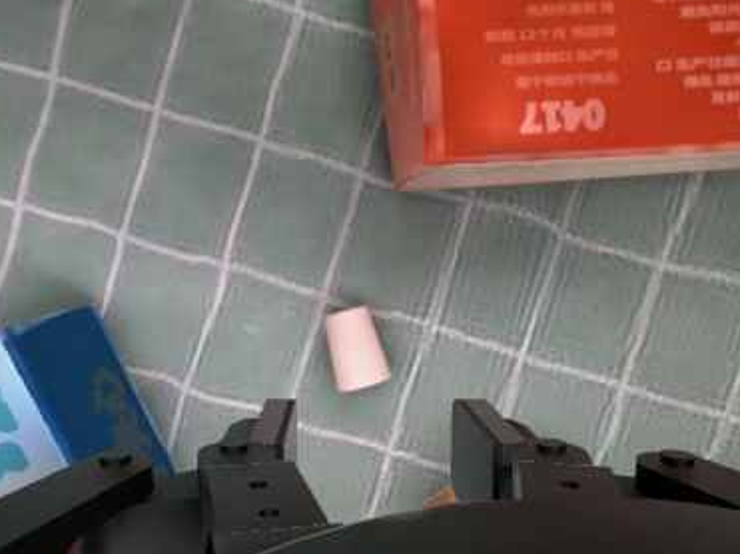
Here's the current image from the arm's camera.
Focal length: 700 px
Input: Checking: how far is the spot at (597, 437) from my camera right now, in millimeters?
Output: 266 millimetres.
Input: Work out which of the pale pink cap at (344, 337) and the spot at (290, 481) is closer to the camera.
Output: The spot at (290, 481).
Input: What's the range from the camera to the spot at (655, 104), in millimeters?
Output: 214 millimetres.
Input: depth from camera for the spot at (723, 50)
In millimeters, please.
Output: 215 millimetres.
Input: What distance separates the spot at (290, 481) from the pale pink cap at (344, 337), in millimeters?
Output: 152 millimetres.
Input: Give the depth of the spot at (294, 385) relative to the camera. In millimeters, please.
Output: 257 millimetres.
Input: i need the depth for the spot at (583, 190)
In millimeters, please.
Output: 262 millimetres.
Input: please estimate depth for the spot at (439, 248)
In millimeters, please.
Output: 257 millimetres.
